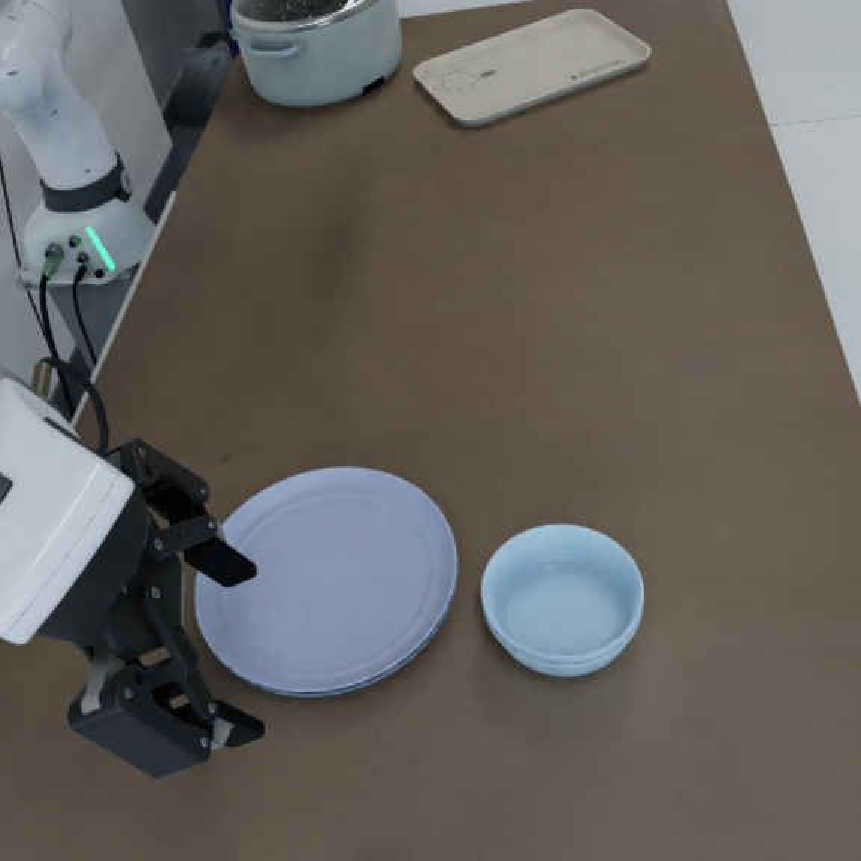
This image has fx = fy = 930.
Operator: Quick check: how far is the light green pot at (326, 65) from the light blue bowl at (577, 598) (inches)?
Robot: 36.6 inches
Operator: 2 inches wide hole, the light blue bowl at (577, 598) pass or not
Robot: No
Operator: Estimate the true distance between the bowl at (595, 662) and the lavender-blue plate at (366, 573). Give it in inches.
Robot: 8.3 inches
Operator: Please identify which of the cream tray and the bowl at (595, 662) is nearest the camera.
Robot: The bowl
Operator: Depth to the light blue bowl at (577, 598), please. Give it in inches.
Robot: 29.1 inches
